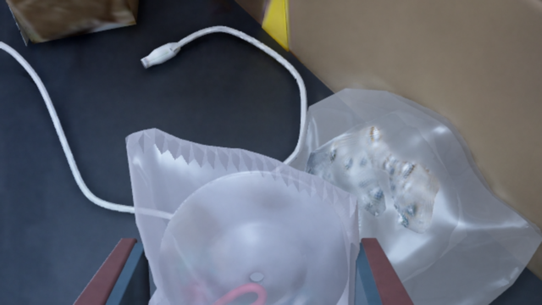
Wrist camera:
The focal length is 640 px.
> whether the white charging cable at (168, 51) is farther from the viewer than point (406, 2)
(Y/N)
Y.
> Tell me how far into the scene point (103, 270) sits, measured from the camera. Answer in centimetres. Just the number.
15.4
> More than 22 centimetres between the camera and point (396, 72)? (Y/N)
Y.
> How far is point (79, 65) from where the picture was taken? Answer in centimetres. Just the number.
50.1
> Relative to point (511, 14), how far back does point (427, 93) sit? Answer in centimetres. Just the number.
8.5
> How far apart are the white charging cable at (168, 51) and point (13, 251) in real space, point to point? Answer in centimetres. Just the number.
18.3
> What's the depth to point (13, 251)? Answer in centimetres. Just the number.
42.0
